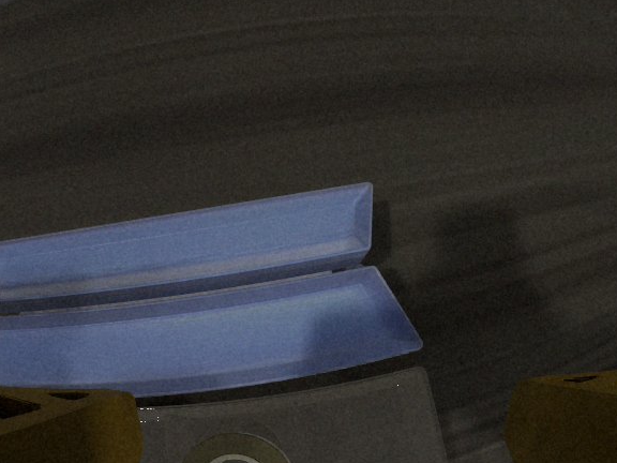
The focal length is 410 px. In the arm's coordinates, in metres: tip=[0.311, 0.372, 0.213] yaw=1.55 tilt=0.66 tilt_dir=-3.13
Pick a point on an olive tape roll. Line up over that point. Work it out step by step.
Olive tape roll: at (208, 459)
Where the gripper would land: (309, 428)
Error right in the picture ≈ -0.047 m
Error up in the picture ≈ -0.017 m
Picture right, in the arm's axes = (cos(yaw), sin(yaw)) = (cos(1.55), sin(1.55)) = (0.021, 1.000)
Picture up, in the arm's axes = (-sin(yaw), cos(yaw)) = (-1.000, 0.021)
Move = error right × picture right + error up × picture up = -0.047 × (0.021, 1.000) + (-0.017) × (-1.000, 0.021) = (0.016, -0.047) m
Target = tip + move = (0.311, 0.372) + (0.016, -0.047) = (0.327, 0.325) m
Distance to move = √(0.016² + (-0.047)²) = 0.050 m
Lined up before moving (within 0.02 m)? 0.050 ≥ 0.02, so no
